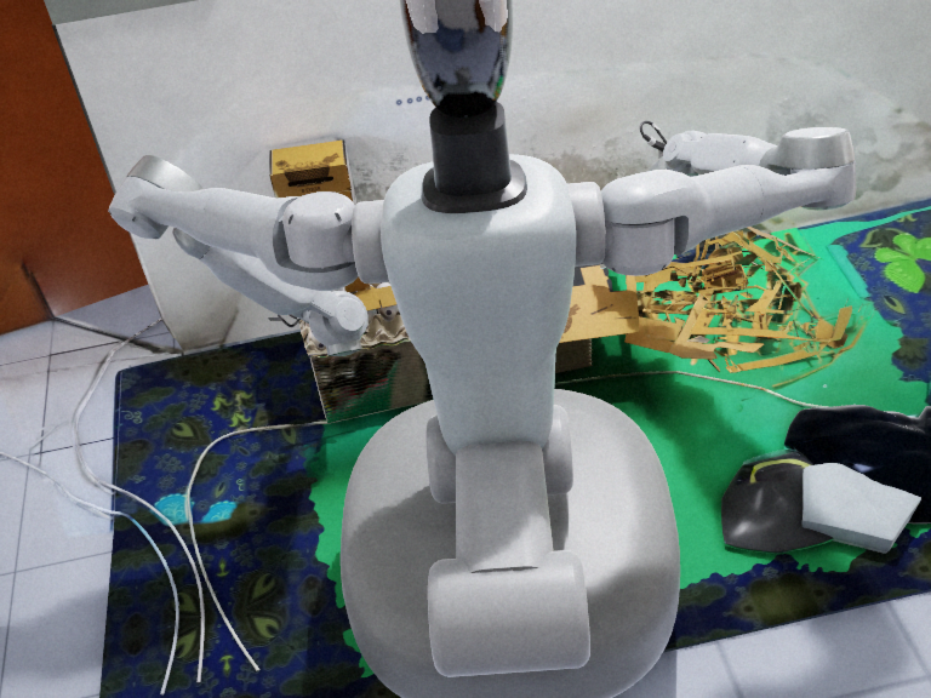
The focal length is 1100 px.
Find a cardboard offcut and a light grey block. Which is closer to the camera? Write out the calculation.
Cardboard offcut: pixel (697, 327), depth ~ 229.0 cm
Light grey block: pixel (850, 519), depth ~ 194.3 cm
Comparison: 194.3 < 229.0
Answer: light grey block
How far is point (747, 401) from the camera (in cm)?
223.7
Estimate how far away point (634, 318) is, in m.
2.209
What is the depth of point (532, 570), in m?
1.389
